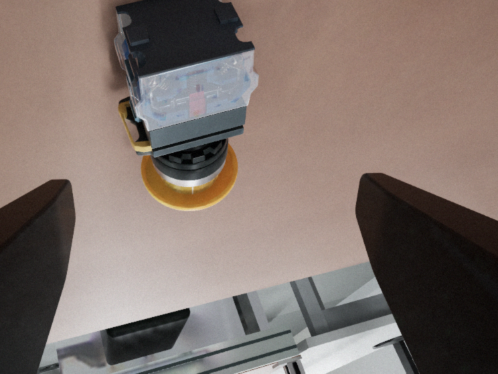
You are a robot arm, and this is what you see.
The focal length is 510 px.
1. Which is closer, the yellow button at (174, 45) or the spot at (333, 50), to the gripper fingertips?
The yellow button.
2. What about the spot at (99, 25), within 1 in of the jaw tips? Return a boolean.
False
3. Ignoring left-right and up-down, how far ahead of the fingers along the tool axis is the spot at (314, 221)?
Around 9 in.
